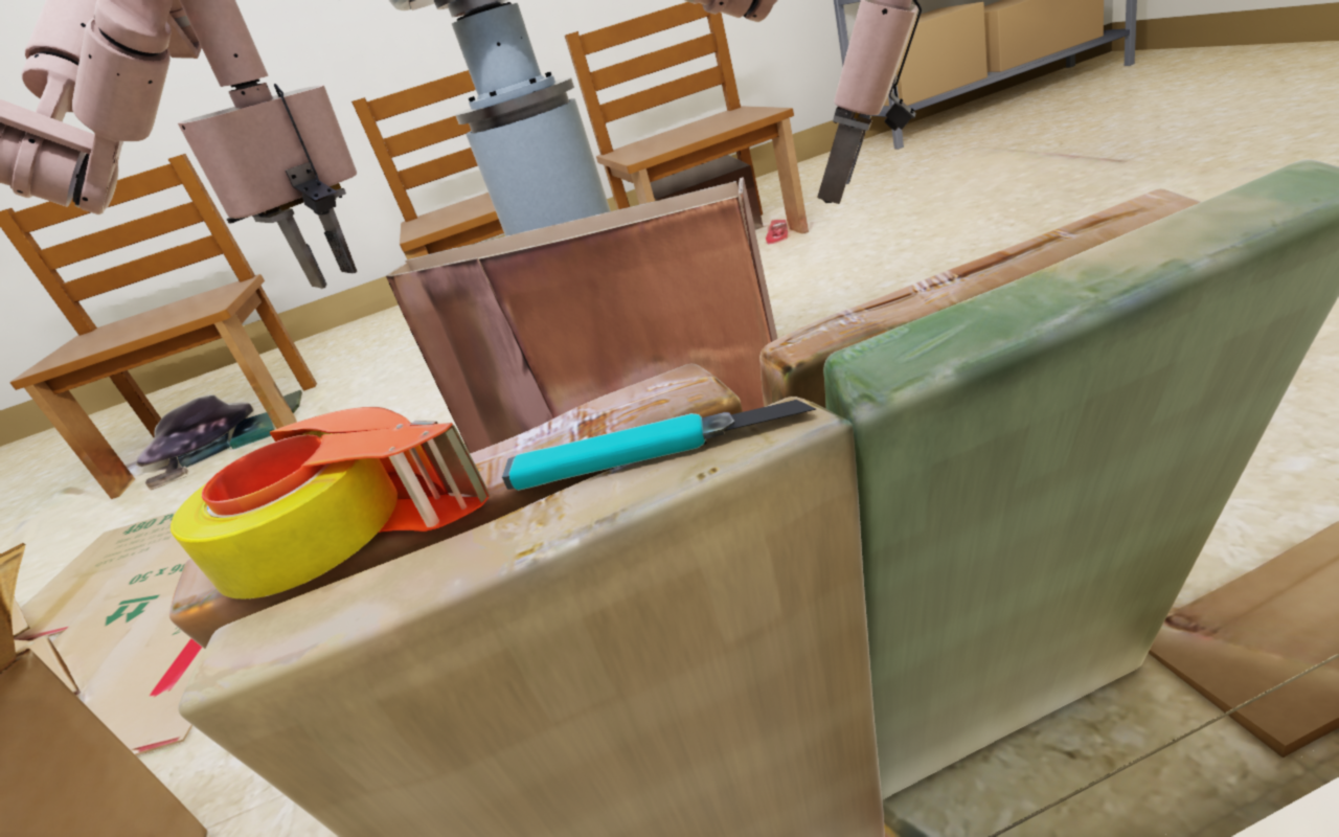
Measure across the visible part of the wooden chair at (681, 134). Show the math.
Actual size: about 75.0 cm
Endpoints: (596, 157), (782, 107)
Apparent size = sqrt((782 - 596)^2 + (157 - 107)^2) = 193 px
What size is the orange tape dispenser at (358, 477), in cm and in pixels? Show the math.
Actual size: about 17.7 cm
Endpoints: (184, 550), (460, 436)
Apparent size = sqrt((460 - 184)^2 + (550 - 436)^2) = 299 px
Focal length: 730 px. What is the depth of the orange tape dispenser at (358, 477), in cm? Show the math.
Distance = focal length * actual size / apparent size = 730 * 17.7 / 299 = 43.2 cm
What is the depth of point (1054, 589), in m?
0.692
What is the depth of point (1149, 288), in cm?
46.6
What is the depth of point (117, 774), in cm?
99.8
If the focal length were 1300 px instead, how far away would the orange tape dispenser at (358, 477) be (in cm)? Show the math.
Distance = focal length * actual size / apparent size = 1300 * 17.7 / 299 = 77.0 cm
